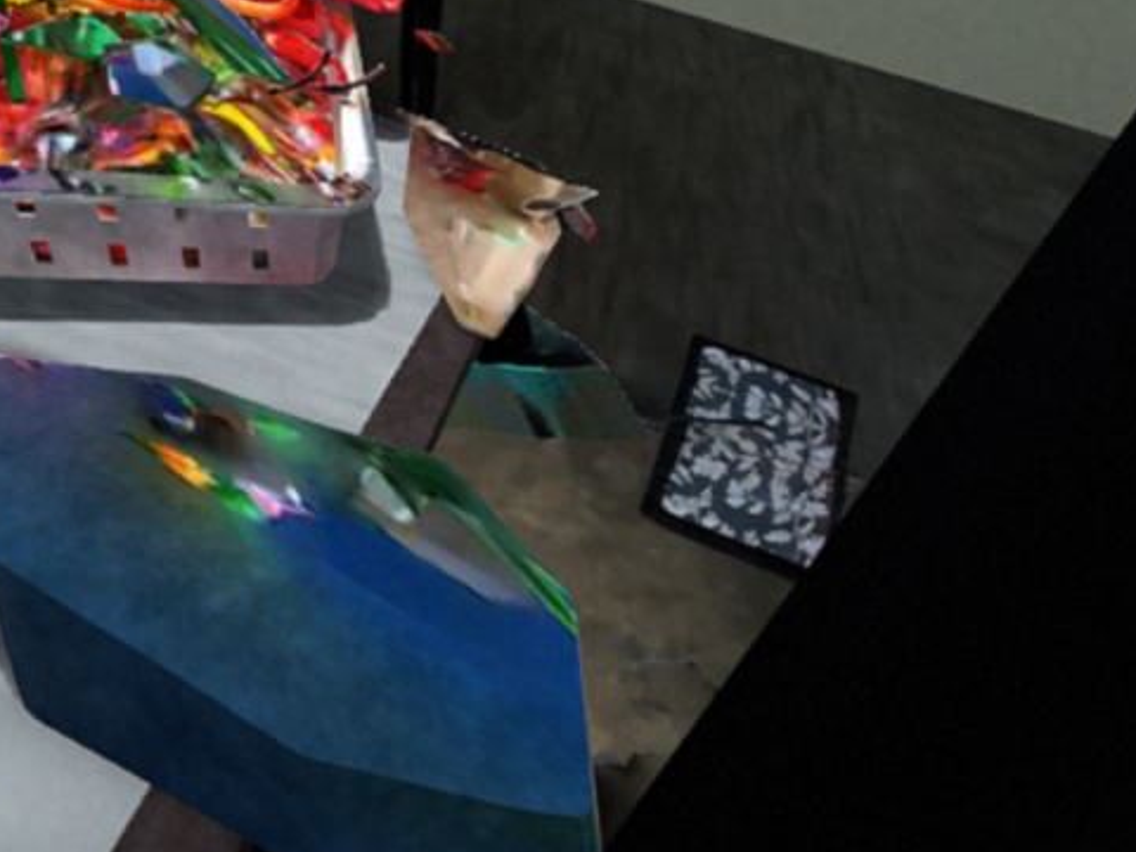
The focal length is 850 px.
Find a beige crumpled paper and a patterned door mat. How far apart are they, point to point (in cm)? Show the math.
Beige crumpled paper: at (479, 242), depth ≈ 55.1 cm
Patterned door mat: at (739, 457), depth ≈ 144.5 cm
Difference in the image plane ≈ 37.9 cm
Depth difference = 144.5 - 55.1 = 89.4 cm
Straight-line distance = √(difference in the image plane² + depth difference²) = √(37.9² + 89.4²) = 97.1 cm
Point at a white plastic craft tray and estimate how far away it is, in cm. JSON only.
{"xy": [297, 235], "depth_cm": 46.5}
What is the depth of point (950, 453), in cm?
22.4
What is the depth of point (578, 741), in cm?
35.5
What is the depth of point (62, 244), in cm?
44.2
